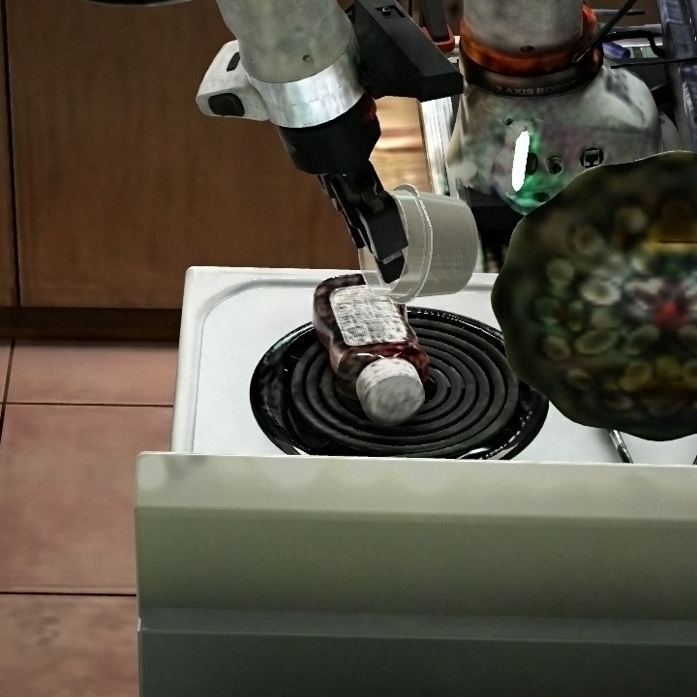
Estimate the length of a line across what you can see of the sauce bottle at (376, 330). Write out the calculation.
Real size ~ 7.3 cm
Edge pixels: (328, 350), (407, 318)
Apparent size = sqrt((407 - 328)**2 + (350 - 318)**2) = 85 px
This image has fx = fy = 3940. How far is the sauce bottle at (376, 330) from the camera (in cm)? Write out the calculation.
Distance = focal length * real size / apparent size = 3940 * 7.3 / 85 = 338.4 cm
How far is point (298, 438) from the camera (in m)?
3.237
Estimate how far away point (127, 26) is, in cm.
448.2
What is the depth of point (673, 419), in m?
2.617
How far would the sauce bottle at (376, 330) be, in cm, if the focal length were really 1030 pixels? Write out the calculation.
Distance = focal length * real size / apparent size = 1030 * 7.3 / 85 = 88.5 cm
